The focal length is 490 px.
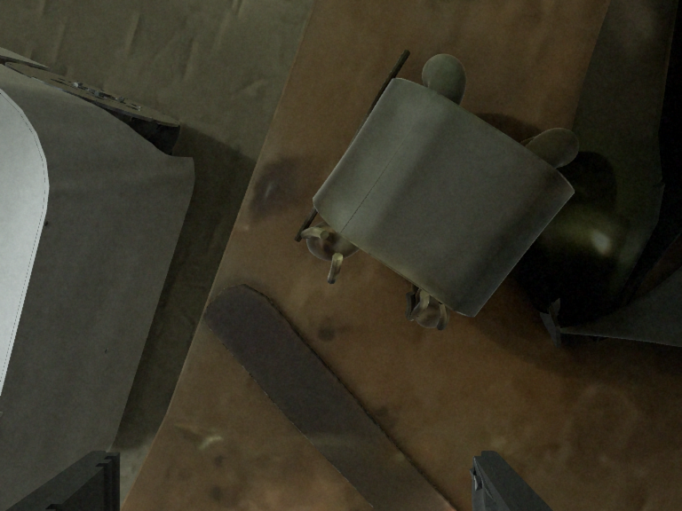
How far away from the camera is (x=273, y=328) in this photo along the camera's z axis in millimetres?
198

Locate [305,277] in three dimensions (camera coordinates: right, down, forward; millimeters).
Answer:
(-14, 9, 195)

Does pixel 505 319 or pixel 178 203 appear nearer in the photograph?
pixel 505 319

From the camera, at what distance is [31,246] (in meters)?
0.392

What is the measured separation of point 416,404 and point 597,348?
0.234 ft

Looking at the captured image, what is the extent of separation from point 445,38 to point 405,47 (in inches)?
0.55

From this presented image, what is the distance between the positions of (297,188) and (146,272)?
47.1 centimetres

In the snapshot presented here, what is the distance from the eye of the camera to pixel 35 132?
14.74 inches

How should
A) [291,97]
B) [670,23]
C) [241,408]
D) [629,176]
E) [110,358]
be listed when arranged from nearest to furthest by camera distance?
[670,23]
[629,176]
[291,97]
[241,408]
[110,358]

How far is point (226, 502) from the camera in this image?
21.8cm

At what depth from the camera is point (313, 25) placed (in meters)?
0.178

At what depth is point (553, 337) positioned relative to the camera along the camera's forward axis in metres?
0.166

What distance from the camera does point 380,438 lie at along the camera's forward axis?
200mm

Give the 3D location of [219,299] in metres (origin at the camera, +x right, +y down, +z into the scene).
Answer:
(-0.049, 0.018, 0.199)

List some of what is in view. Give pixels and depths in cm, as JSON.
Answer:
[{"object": "long dark metal strip", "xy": [321, 396], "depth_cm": 20.0}]

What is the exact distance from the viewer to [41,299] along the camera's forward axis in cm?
42.3

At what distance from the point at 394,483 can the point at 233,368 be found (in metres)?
0.082

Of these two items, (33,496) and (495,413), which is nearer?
(33,496)
